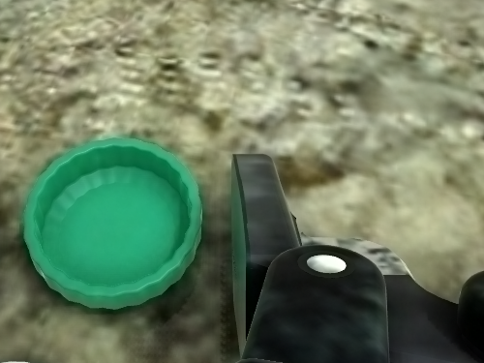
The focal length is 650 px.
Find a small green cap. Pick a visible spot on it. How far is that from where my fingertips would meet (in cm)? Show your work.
Where the fingertips would meet: at (113, 209), depth: about 11.5 cm
Small green cap: at (114, 246), depth: about 12.1 cm
Forward = object depth - fingertip depth = 12.1 - 11.5 = 0.6 cm
Right of the fingertips: about 0.0 cm
Down from the fingertips: about 0.8 cm
Total distance = sqrt(forward^2 + right^2 + down^2) = sqrt(0.6^2 + 0.0^2 + 0.8^2) = 1.0 cm
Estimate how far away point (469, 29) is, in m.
0.16
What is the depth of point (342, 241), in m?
0.08
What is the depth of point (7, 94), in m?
0.15
